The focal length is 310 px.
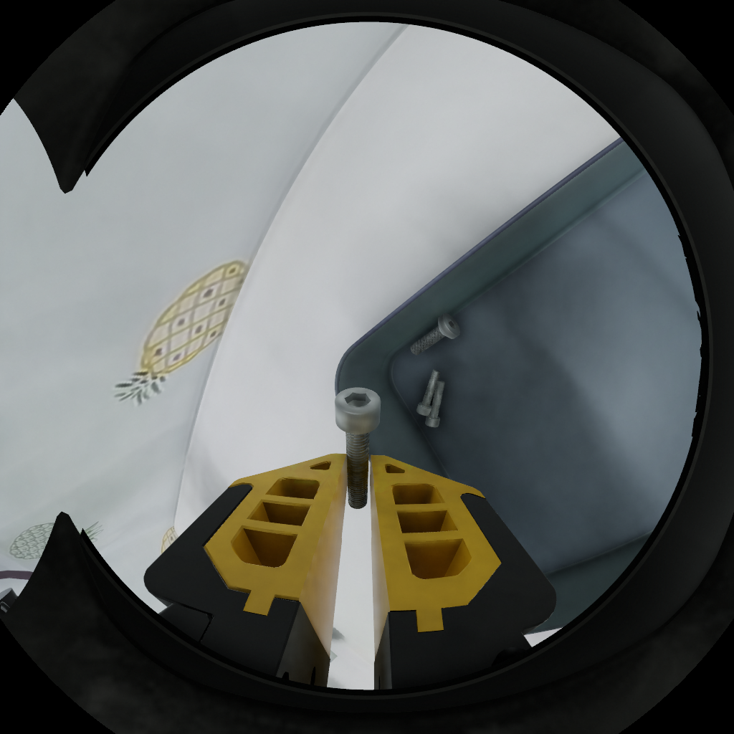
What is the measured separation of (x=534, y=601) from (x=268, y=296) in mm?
232

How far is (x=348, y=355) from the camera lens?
5.41 inches

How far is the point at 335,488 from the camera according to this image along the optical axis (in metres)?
0.068

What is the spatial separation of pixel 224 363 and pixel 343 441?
0.476 feet

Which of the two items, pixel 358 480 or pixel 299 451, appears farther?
pixel 299 451

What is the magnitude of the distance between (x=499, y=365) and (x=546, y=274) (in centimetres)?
5.0

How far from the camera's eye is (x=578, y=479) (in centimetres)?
12.3

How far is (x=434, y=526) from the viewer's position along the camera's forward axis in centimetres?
6.2

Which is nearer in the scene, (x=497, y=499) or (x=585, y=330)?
(x=585, y=330)

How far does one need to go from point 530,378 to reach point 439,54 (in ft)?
0.678

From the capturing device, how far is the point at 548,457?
131 millimetres

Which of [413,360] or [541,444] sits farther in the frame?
[413,360]

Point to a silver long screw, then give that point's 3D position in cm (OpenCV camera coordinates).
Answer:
(358, 425), at (-0.2, 1.5, 7.9)

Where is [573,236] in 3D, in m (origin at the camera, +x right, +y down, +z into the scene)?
(0.095, -0.060, 0.110)

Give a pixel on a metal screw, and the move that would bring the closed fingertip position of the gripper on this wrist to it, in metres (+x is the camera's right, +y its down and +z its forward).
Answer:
[431,338], offset (0.035, -0.046, 0.053)

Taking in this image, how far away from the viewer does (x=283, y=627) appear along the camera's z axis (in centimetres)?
2.8

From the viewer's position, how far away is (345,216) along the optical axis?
174 mm

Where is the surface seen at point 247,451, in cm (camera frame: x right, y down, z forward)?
(-11.4, 8.1, 27.1)

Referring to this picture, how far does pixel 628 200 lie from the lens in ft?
0.294
